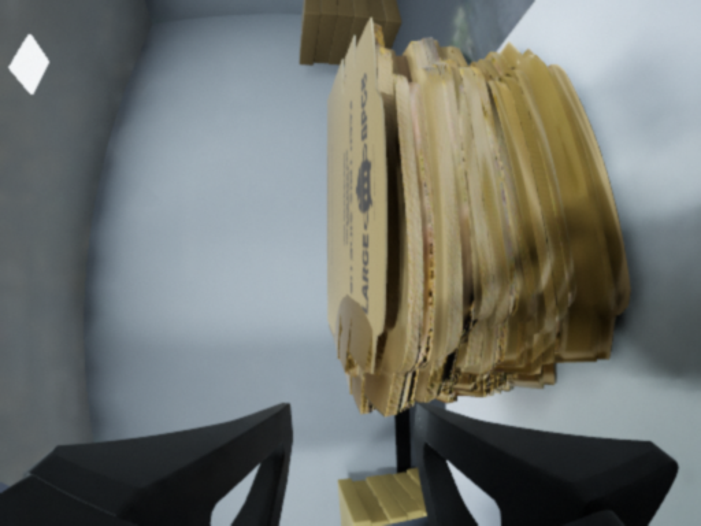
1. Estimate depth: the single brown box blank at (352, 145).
21.7 cm.
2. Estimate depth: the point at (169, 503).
2.8 cm.
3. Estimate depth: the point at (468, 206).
15.9 cm.
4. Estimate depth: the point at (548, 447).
3.8 cm.
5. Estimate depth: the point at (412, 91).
16.0 cm.
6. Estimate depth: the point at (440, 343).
15.4 cm.
